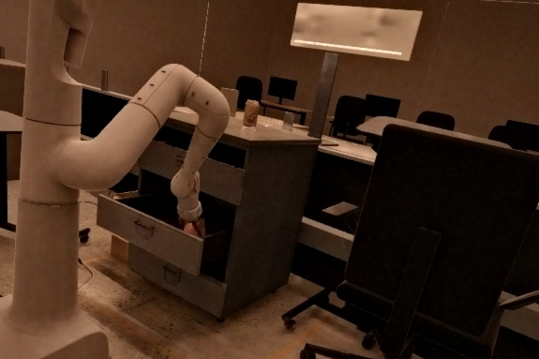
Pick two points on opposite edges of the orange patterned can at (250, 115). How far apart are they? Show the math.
True span: about 12.5 cm
Endpoints: (248, 127), (253, 100)
Span in the image = sqrt((253 - 248)^2 + (127 - 100)^2) = 27 px
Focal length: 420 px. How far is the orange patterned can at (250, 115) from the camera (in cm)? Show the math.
Distance = focal length * true span / span in the image = 420 * 12.5 / 27 = 194.4 cm
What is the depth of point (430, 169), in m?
1.119
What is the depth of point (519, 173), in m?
1.007
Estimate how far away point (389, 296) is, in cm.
124.4
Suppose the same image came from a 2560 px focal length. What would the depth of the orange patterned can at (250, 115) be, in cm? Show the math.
Distance = focal length * true span / span in the image = 2560 * 12.5 / 27 = 1185.2 cm
